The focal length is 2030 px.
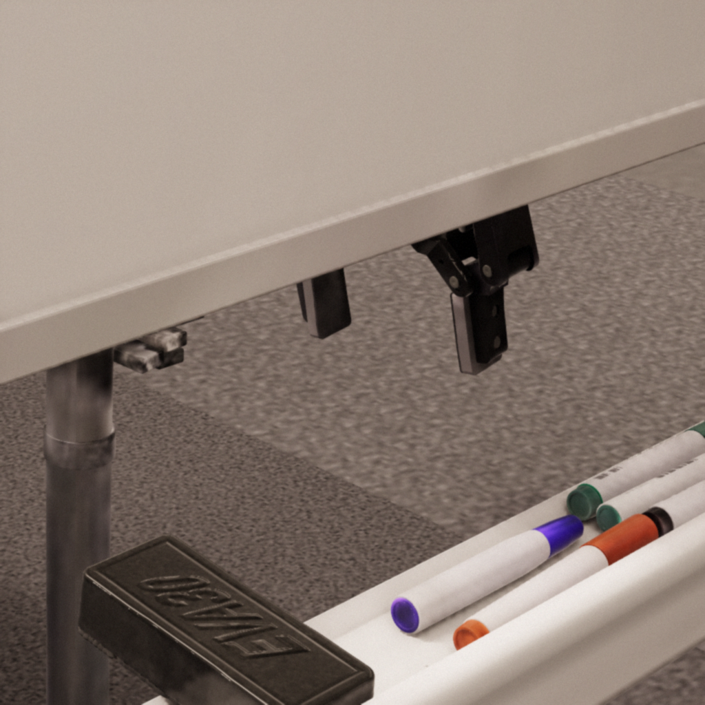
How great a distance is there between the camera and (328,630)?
86.0cm

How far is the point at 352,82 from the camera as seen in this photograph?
64.9 cm

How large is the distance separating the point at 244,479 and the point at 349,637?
1834mm

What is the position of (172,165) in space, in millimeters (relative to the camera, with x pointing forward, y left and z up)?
(602, 53, 56)

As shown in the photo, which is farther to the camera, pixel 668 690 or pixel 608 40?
pixel 668 690

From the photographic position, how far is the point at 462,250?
0.856 m

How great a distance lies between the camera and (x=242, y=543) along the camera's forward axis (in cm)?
252.9

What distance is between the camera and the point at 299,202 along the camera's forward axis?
0.648 meters

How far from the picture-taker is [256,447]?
109.49 inches

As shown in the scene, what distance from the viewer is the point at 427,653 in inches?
33.56

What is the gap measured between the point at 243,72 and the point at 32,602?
6.031 ft

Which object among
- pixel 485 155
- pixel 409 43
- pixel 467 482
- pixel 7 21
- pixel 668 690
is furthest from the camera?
pixel 467 482

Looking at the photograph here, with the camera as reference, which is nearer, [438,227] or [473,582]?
[438,227]

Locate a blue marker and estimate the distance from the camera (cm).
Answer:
[429, 602], 86.2 cm

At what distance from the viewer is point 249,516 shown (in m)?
2.595

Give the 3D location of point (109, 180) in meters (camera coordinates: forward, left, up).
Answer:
(0.585, 0.070, 0.050)

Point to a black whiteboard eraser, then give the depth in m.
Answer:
(185, 600), 0.809 m

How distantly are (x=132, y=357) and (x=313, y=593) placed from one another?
1.194 meters

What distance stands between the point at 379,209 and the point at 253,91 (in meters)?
0.076
